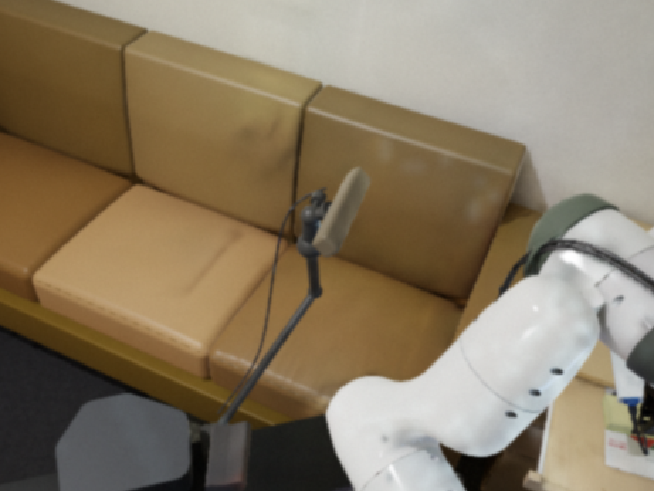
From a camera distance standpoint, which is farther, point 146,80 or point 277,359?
point 146,80

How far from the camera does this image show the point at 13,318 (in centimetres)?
201.4

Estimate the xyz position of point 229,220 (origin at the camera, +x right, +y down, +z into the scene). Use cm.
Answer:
(-30.9, -7.8, 208.0)

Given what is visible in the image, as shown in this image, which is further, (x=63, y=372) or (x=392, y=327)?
(x=63, y=372)

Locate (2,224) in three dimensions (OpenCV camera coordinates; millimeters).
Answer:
(-968, -61, 1973)

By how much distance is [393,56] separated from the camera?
5.591ft

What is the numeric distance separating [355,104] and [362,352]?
0.666 metres

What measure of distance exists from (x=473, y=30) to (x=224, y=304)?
0.963 m

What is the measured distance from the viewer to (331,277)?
191.6 centimetres

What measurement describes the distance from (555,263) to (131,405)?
2.582 ft

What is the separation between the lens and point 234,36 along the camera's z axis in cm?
187.8

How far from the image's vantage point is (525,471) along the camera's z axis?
5.487 ft

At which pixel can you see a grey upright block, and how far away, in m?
[230,476], 0.877 m

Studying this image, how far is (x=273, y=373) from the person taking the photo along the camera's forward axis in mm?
1680

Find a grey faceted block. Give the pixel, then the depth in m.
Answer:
(148, 467), 1.064 m

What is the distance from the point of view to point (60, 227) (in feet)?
6.553

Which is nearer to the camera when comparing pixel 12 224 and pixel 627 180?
pixel 627 180

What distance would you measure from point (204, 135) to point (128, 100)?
11.05 inches

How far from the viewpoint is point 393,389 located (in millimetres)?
745
